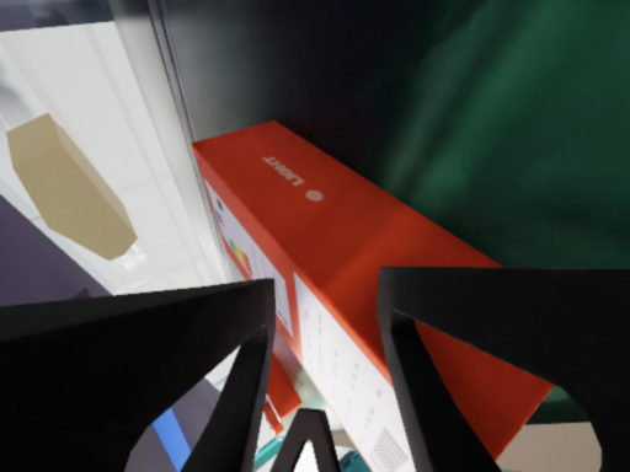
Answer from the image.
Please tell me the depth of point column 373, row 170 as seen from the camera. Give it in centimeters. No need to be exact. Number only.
13
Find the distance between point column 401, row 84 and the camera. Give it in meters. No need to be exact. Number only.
0.10
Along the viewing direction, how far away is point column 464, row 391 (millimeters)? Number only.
69
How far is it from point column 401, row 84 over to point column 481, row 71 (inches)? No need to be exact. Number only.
1
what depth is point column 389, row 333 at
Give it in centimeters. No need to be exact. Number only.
7
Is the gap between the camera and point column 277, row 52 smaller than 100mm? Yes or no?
No.
